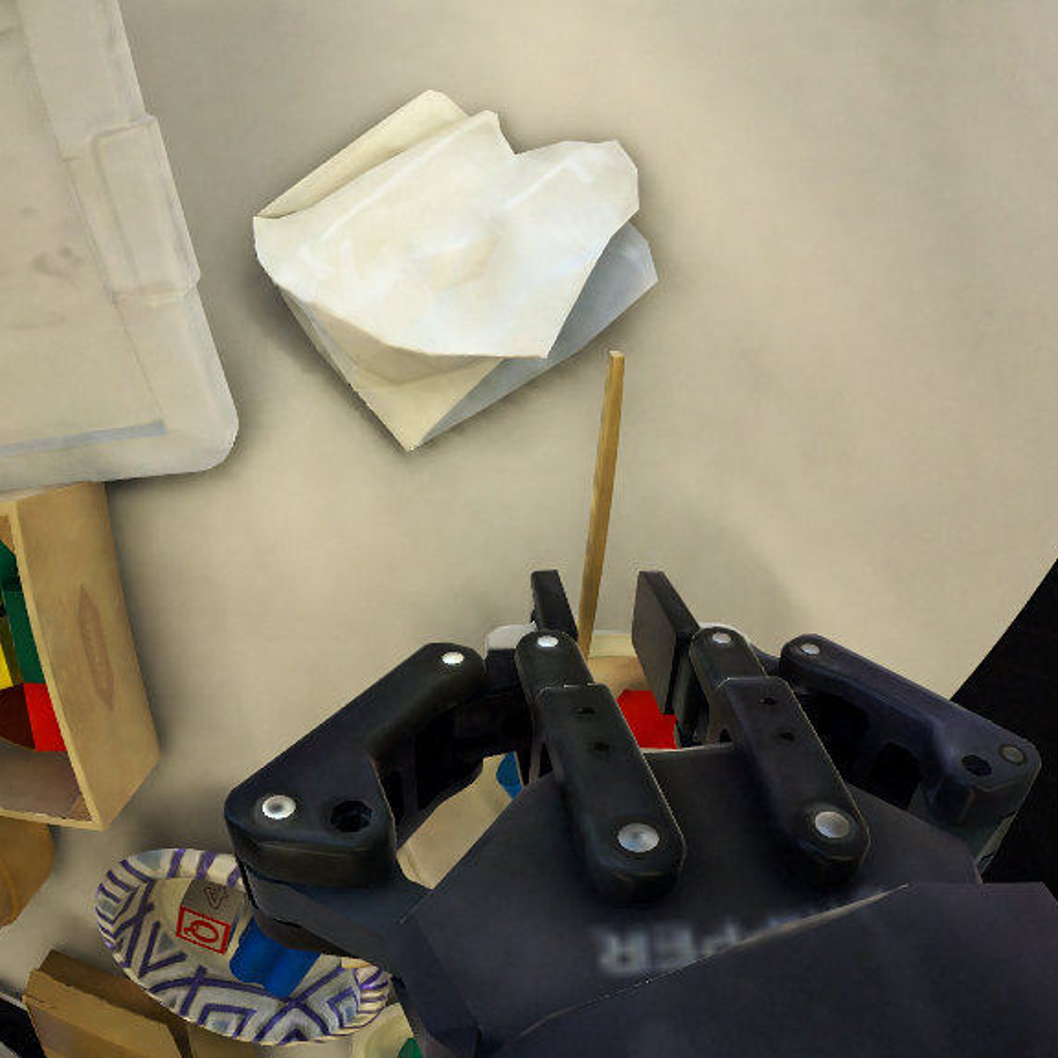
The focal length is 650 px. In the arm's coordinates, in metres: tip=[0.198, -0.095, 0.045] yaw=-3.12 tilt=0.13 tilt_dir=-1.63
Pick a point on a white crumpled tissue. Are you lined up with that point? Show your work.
White crumpled tissue: at (526, 270)
Where the gripper would land: (589, 594)
Gap right in the image ≈ -0.015 m
Gap up in the image ≈ 0.092 m
Image right, in the arm's axes = (cos(yaw), sin(yaw)) = (cos(-3.12), sin(-3.12)) = (-1.000, -0.022)
Image up, in the arm's axes = (-sin(yaw), cos(yaw)) = (0.022, -1.000)
Move = gap right × image right + gap up × image up = -0.015 × (-1.000, -0.022) + 0.092 × (0.022, -1.000) = (0.017, -0.092) m
Goal = tip + move = (0.198, -0.095) + (0.017, -0.092) = (0.215, -0.187) m
Length of the move = √(0.017² + (-0.092)²) = 0.094 m
Lined up (within 0.02 m)? 0.094 ≥ 0.02, so no
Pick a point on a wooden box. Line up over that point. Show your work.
Wooden box: at (111, 726)
Where the gripper would land: (589, 594)
Gap right in the image ≈ -0.176 m
Gap up in the image ≈ -0.072 m
Image right, in the arm's axes = (cos(yaw), sin(yaw)) = (cos(-3.12), sin(-3.12)) = (-1.000, -0.022)
Image up, in the arm's axes = (-sin(yaw), cos(yaw)) = (0.022, -1.000)
Move = gap right × image right + gap up × image up = -0.176 × (-1.000, -0.022) + (-0.072) × (0.022, -1.000) = (0.174, 0.076) m
Goal = tip + move = (0.198, -0.095) + (0.174, 0.076) = (0.372, -0.019) m
Length of the move = √(0.174² + 0.076²) = 0.190 m
Lined up before moving (within 0.02 m)? 0.190 ≥ 0.02, so no
